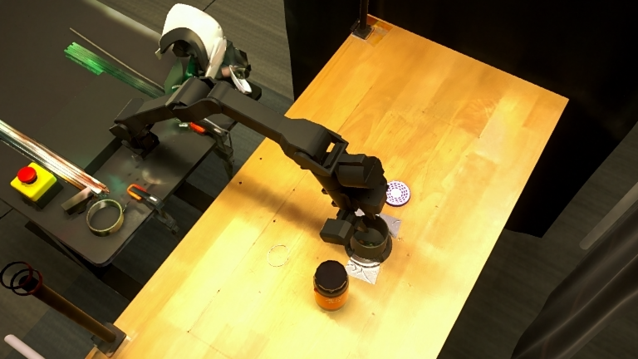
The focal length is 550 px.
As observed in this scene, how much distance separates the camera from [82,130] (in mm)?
1361

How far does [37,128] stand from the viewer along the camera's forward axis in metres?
1.420

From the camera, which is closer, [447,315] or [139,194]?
[447,315]

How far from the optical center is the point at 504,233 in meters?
2.148

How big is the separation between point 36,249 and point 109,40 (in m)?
1.040

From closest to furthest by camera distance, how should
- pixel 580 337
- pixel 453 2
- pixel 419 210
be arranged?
pixel 580 337 → pixel 419 210 → pixel 453 2

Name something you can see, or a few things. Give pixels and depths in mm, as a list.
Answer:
- jar [332,277]: 1044 mm
- white curved shell [214,48]: 1334 mm
- tape roll [112,203]: 1284 mm

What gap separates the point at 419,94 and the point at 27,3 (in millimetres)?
1208

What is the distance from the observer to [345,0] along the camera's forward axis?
5.223 ft

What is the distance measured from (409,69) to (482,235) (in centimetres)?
50.1

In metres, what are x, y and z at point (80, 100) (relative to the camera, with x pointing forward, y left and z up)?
(1.408, 0.611, 0.202)

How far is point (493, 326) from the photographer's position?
1966 mm

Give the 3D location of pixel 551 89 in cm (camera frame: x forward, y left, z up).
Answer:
(146.5, -62.0, 24.1)

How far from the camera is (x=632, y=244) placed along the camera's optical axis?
1133mm

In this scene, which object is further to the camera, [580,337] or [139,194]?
[139,194]

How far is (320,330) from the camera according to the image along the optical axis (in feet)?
3.663

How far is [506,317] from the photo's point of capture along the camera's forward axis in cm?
197.9

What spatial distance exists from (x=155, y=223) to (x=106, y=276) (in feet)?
0.979
